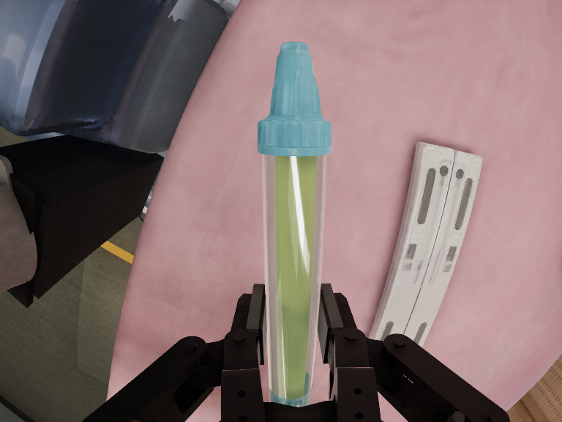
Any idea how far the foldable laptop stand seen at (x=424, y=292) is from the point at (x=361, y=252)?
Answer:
74 millimetres.
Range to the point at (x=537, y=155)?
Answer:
210 millimetres.
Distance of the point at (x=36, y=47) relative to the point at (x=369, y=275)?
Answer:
359 millimetres.
